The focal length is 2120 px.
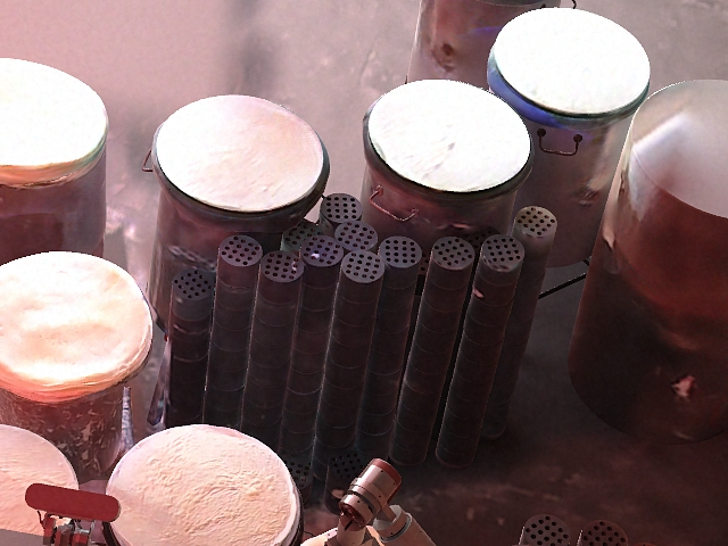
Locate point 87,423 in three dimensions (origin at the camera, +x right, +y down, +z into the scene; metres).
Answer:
(-0.593, 0.323, 4.544)

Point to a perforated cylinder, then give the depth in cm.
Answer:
(540, 232), 497.4 cm

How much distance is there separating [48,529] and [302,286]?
1522 millimetres

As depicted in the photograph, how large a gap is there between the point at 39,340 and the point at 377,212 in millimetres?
997

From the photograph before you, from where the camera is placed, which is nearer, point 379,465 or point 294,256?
point 379,465

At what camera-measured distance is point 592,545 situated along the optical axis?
4.407 metres

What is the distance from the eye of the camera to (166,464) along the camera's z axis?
4.300m

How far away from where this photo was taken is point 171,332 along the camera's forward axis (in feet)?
16.585

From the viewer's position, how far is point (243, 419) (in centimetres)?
519.5

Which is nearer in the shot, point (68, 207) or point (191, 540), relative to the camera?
point (191, 540)

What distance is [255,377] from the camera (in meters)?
5.052

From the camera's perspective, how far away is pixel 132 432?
15.802 feet

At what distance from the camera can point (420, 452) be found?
17.661ft

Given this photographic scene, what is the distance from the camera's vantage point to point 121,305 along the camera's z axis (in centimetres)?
453.0

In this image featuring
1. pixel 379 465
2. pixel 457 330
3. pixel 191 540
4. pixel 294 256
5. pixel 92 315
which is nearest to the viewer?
pixel 379 465

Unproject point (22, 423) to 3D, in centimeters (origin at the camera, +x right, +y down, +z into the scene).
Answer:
(-73.2, 32.3, 454.6)

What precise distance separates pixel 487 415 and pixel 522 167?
30.13 inches

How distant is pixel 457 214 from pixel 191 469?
1033 mm
